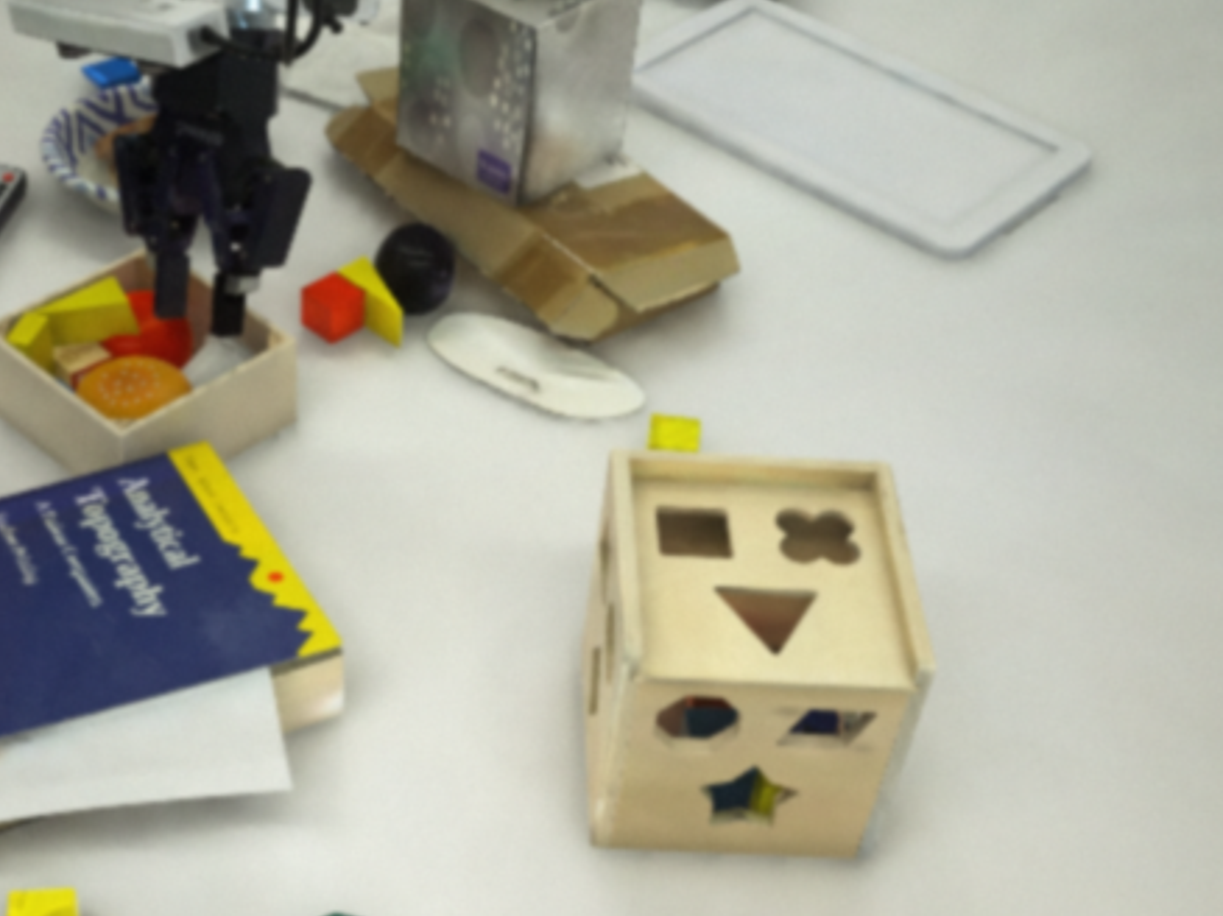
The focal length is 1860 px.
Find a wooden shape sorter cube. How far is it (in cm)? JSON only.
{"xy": [710, 610], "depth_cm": 85.7}
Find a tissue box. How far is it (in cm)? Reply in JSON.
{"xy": [490, 18], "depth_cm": 115.0}
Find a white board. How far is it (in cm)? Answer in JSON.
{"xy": [922, 129], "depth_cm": 141.0}
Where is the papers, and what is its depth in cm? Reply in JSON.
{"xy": [213, 733], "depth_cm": 88.8}
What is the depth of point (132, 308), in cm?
113.2
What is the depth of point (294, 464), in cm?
110.6
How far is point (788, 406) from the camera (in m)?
1.173
